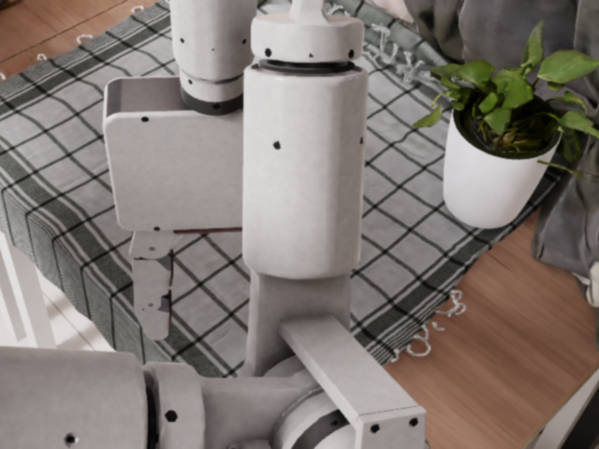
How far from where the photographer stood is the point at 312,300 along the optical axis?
1.858 ft

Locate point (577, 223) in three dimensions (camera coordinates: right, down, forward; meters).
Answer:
(0.361, -0.002, 1.188)

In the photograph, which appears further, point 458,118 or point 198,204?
point 458,118

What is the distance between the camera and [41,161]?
1.292 meters

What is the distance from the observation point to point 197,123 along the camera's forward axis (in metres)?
0.618

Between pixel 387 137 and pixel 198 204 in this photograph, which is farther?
pixel 387 137

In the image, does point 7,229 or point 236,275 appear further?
point 7,229

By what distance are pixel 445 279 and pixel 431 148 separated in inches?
9.74

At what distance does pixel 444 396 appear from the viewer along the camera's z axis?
109.3 cm

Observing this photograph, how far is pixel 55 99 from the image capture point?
137.6 cm

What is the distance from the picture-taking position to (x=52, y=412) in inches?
17.47

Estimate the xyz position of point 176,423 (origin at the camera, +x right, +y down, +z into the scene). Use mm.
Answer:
(-64, 103, 471)

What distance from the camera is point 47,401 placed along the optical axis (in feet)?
1.461

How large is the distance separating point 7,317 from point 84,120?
707 millimetres

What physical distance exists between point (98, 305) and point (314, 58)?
2.553 ft

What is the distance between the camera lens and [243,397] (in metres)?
0.506

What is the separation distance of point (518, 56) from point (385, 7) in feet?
0.966
